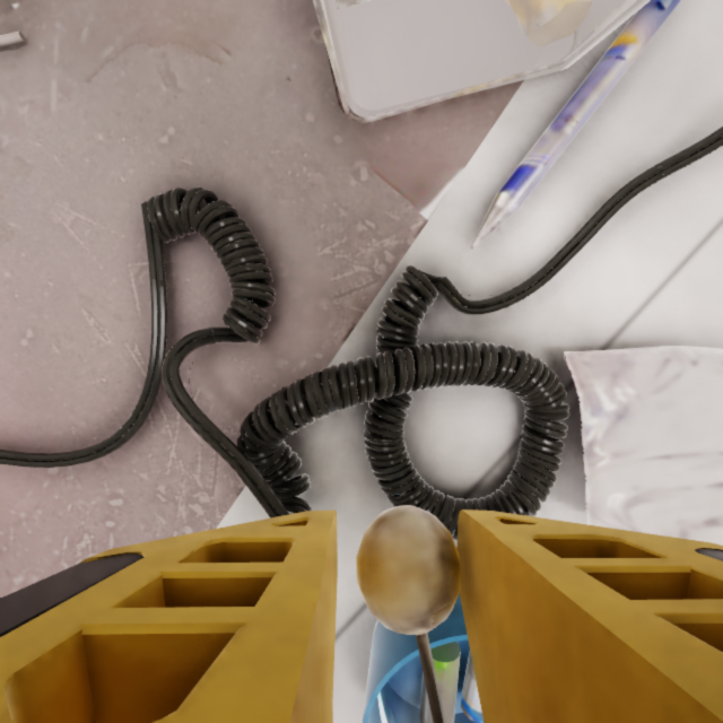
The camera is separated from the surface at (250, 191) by 12.7 cm.
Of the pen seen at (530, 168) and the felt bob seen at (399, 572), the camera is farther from the pen.
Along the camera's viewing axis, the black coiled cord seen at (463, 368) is 11.4 cm out.
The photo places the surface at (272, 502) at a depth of 10.6 cm.
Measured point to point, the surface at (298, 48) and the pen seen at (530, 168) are 7.9 cm apart.
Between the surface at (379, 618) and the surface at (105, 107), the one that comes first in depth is the surface at (379, 618).
